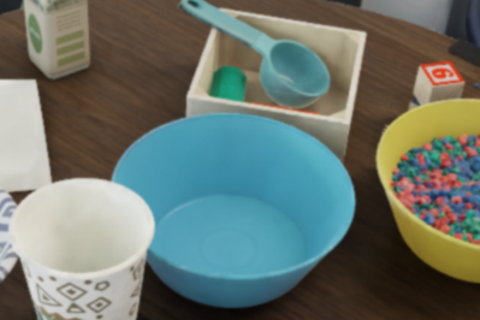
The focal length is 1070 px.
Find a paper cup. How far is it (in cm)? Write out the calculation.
Pixel: (69, 235)
Edge pixels: (31, 293), (146, 255)
Size in the image = sqrt((146 - 31)^2 + (293 - 255)^2) = 121 px
True size ≈ 7.7 cm
Depth = focal length * true size / size in the image = 1070 * 7.7 / 121 = 68.1 cm
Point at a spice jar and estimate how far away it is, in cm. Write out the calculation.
Pixel: (60, 18)
Edge pixels: (26, 35), (88, 32)
Size in the image = sqrt((88 - 26)^2 + (35 - 32)^2) = 62 px
True size ≈ 5.6 cm
Depth = focal length * true size / size in the image = 1070 * 5.6 / 62 = 96.6 cm
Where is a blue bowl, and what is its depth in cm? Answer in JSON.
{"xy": [206, 205], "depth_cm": 84.3}
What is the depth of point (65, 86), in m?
0.938
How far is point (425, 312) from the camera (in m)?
0.792
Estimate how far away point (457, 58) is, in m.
1.022
